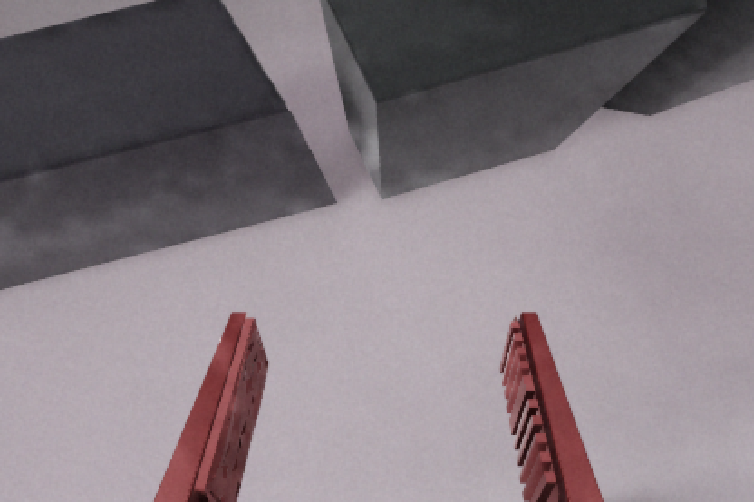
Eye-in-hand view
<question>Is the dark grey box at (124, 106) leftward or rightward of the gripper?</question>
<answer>Left</answer>
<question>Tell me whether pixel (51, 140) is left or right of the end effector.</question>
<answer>Left</answer>
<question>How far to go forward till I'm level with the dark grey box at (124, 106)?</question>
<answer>Around 321 millimeters</answer>
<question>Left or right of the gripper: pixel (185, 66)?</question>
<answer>Left</answer>
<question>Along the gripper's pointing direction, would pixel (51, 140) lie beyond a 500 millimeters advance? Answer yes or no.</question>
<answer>No</answer>
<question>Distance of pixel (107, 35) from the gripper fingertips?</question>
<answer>Around 448 millimeters</answer>
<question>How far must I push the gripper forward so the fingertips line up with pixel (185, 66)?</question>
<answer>Around 349 millimeters</answer>
